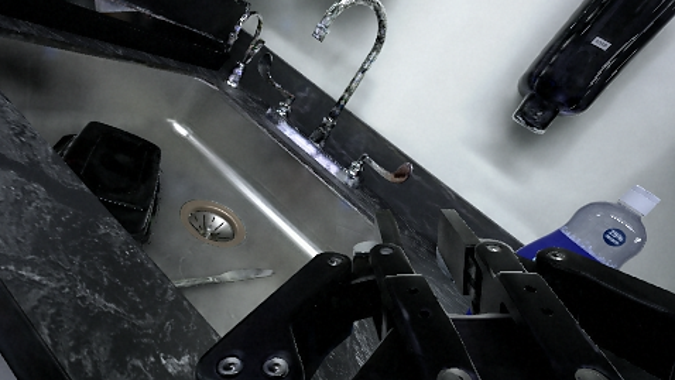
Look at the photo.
how far left-right is the steel knife located at (235, 274) relative to the hand
In m, please. Answer: Roughly 0.188 metres to the left for the steel knife located at (235, 274).
how far left-right is the surface at (40, 219) relative to the hand
In m, please. Answer: Roughly 0.244 metres to the left for the surface at (40, 219).
how far left-right is the surface at (161, 256) relative to the hand
In m, please. Answer: Roughly 0.272 metres to the left for the surface at (161, 256).
how far left-right is the surface at (165, 339) relative to the hand
In m, please. Answer: Roughly 0.148 metres to the left for the surface at (165, 339).
Based on the hand-eye camera, up or down to aim at the steel knife located at (235, 274)? Answer: Down, as the camera sees it.
Advance the TCP 0.1 metres along its approach direction: would it remain short of the steel knife located at (235, 274)? Answer: Yes
